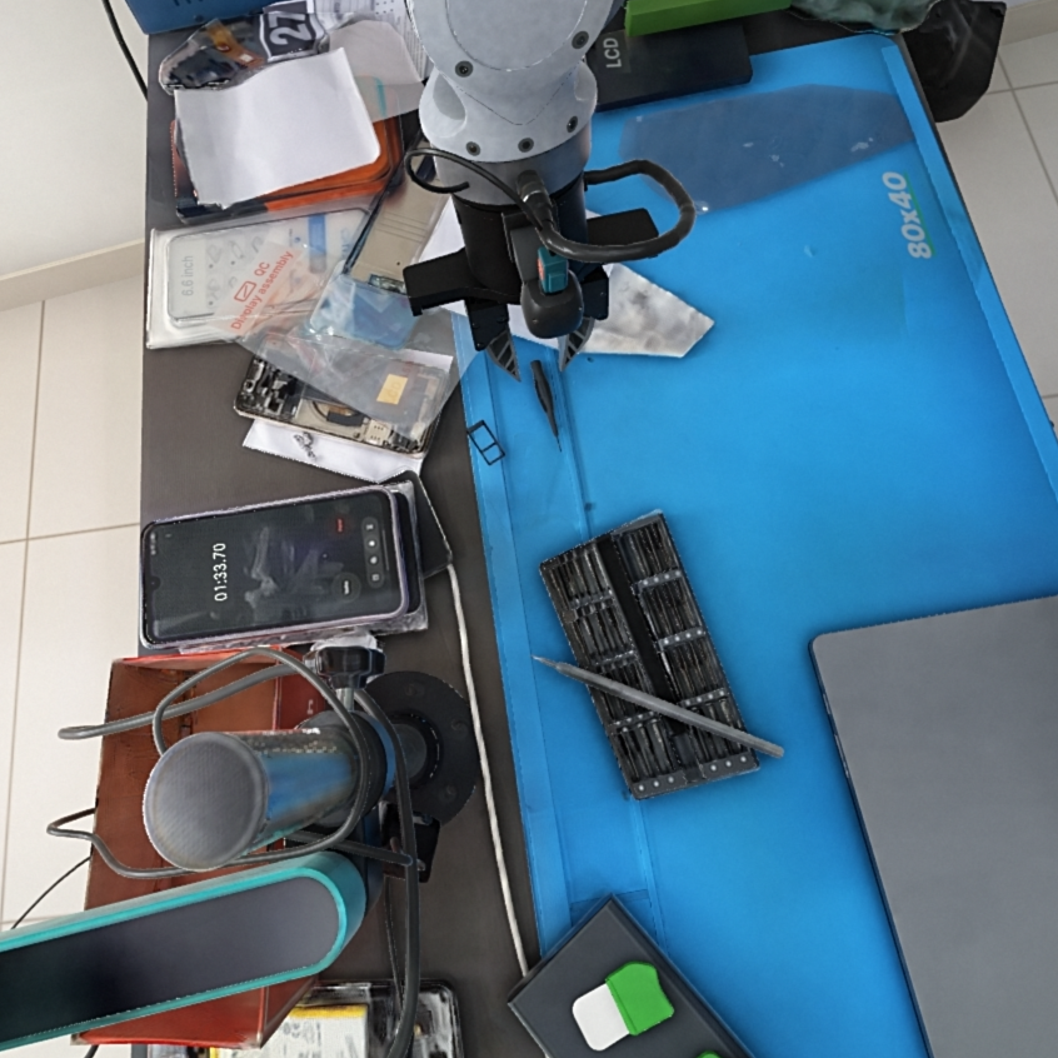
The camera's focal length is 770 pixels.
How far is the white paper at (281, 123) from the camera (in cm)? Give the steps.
Actual span ≈ 14.3 cm
Edge pixels: (178, 156), (362, 99)
Span in the image = √((362 − 178)² + (156 − 99)²) = 193 px
Distance = focal length × actual span / span in the image = 770 × 14.3 / 193 = 57.1 cm
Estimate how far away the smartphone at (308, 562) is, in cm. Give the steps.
Actual span ≈ 16.6 cm
Edge pixels: (140, 584), (402, 550)
Span in the image = √((402 − 140)² + (584 − 550)²) = 264 px
Distance = focal length × actual span / span in the image = 770 × 16.6 / 264 = 48.4 cm
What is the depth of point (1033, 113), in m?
1.440
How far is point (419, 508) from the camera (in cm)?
51.0
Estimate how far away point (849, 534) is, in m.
0.482
